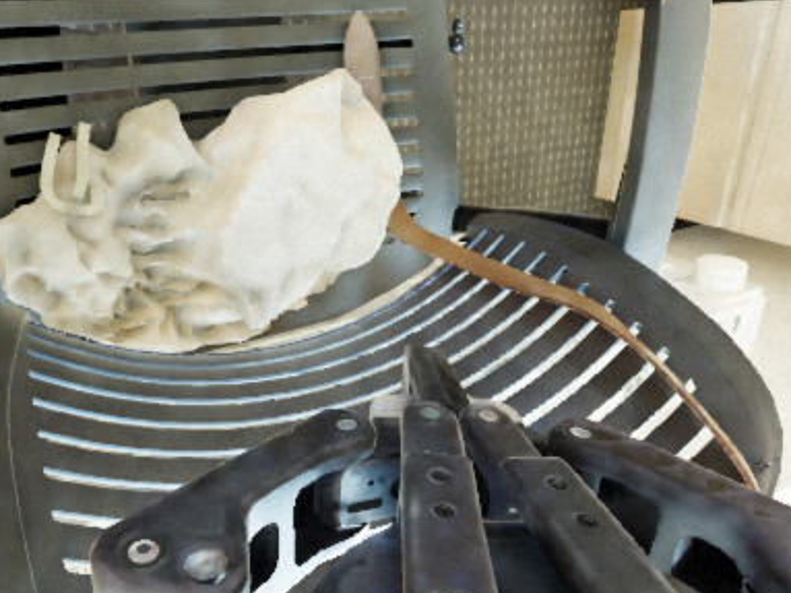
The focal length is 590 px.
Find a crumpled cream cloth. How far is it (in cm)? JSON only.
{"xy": [240, 199], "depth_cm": 47.7}
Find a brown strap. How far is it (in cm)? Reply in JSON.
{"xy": [478, 267], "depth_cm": 49.1}
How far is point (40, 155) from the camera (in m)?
0.485
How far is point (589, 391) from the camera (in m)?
0.401
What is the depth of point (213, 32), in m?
0.523
